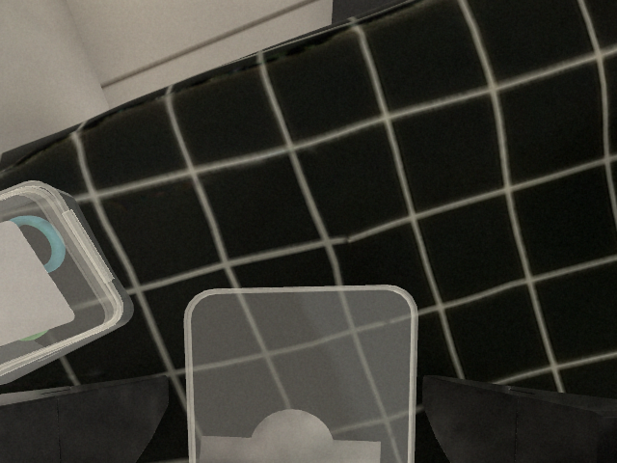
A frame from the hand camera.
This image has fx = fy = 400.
In terms of distance to the camera, between pixel (462, 419) and pixel (153, 135) the larger belongs to pixel (153, 135).
The range from the camera to pixel (527, 123) is 5 inches.
From the camera's viewpoint, the farther of pixel (427, 62) and pixel (593, 363) is pixel (593, 363).
From the lens, pixel (25, 374) is about 6 inches away.
From pixel (153, 135) to pixel (181, 354) it is 3 inches.
Pixel (181, 354) is at a depth of 6 inches.
A string stretched from pixel (593, 363) to pixel (527, 123) would measure 4 inches.
